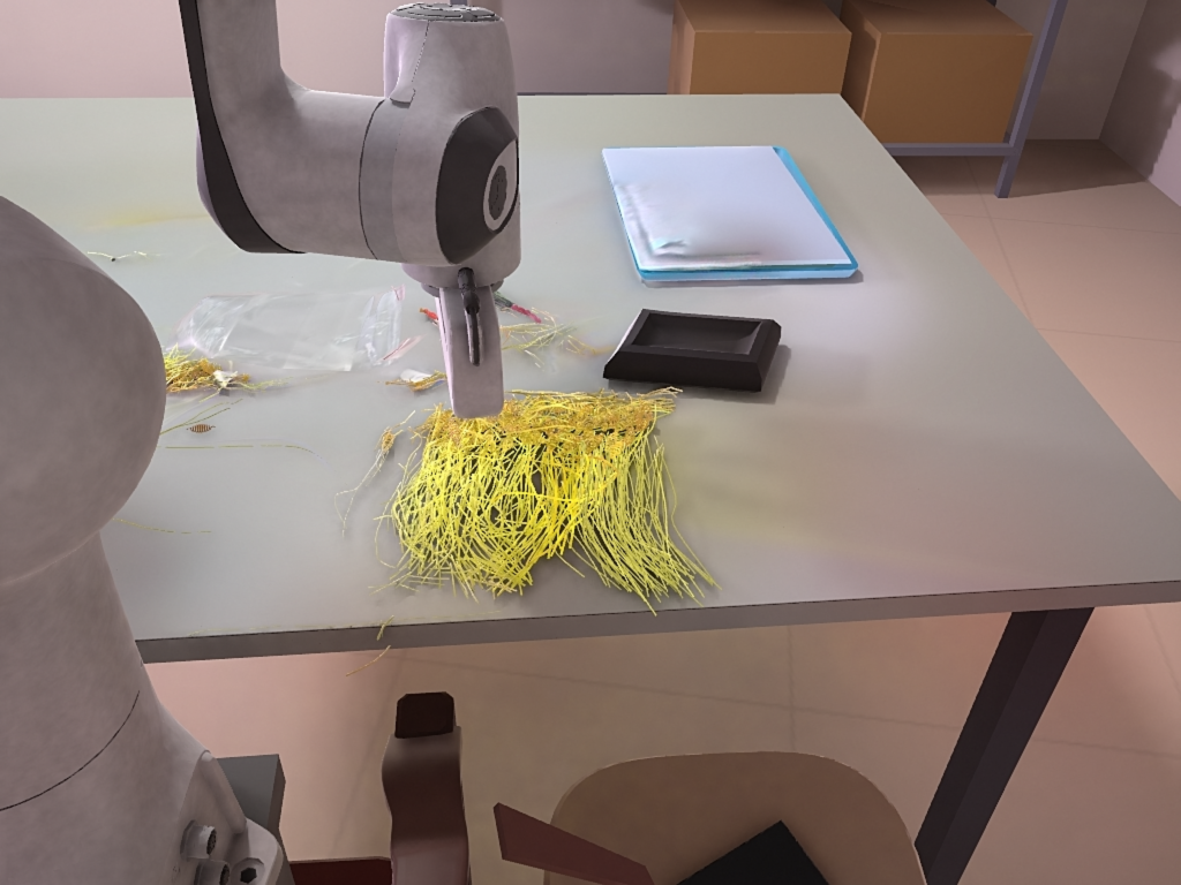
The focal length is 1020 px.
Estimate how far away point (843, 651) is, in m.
1.615
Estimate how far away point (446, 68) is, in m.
0.595
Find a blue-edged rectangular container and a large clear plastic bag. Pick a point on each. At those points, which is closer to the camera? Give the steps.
Blue-edged rectangular container: at (747, 273), depth ≈ 105.2 cm
Large clear plastic bag: at (268, 339), depth ≈ 90.3 cm
Compare the depths: 90.3 < 105.2
Closer to the camera: large clear plastic bag
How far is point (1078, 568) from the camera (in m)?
0.740
